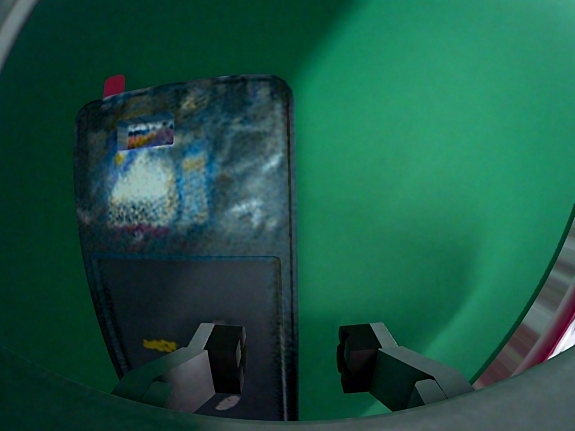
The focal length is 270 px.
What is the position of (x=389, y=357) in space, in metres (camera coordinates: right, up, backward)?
(0.028, -0.038, -0.063)

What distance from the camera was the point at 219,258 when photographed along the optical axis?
8.9cm

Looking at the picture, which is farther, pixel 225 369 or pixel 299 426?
pixel 225 369

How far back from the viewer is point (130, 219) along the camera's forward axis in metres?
0.085

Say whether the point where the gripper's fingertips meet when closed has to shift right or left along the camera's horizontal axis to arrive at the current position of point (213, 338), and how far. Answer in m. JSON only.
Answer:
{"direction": "left", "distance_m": 0.024}

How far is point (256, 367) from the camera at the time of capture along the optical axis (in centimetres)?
9.6

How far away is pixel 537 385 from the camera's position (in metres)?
0.029

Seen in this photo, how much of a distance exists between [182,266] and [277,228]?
3.7 centimetres

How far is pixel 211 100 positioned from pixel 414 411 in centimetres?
9.5

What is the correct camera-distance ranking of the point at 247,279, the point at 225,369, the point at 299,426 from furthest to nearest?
the point at 247,279 → the point at 225,369 → the point at 299,426

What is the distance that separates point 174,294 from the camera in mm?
91

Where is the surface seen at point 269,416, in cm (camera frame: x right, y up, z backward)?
(-0.8, -9.3, -10.1)

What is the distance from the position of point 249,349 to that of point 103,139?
0.096 meters

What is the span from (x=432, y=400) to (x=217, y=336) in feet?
0.200

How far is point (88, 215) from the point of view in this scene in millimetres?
84

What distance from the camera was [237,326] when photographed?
81mm

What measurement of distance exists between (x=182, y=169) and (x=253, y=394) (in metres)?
0.095

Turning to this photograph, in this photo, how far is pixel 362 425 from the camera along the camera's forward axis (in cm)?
3.3

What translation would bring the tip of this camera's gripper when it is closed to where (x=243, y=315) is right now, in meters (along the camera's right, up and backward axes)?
(-0.017, 0.008, -0.005)

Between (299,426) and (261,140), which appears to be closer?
(299,426)

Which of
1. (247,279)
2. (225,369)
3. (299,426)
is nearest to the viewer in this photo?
(299,426)

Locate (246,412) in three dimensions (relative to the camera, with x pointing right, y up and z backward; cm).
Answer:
(-1.9, -9.1, -10.0)

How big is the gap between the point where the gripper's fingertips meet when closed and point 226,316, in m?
0.025

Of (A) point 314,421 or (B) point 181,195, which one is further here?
(B) point 181,195

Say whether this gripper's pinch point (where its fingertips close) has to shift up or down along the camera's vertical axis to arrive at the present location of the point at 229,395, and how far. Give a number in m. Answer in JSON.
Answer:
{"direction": "down", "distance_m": 0.035}

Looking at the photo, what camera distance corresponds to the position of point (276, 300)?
3.59 inches
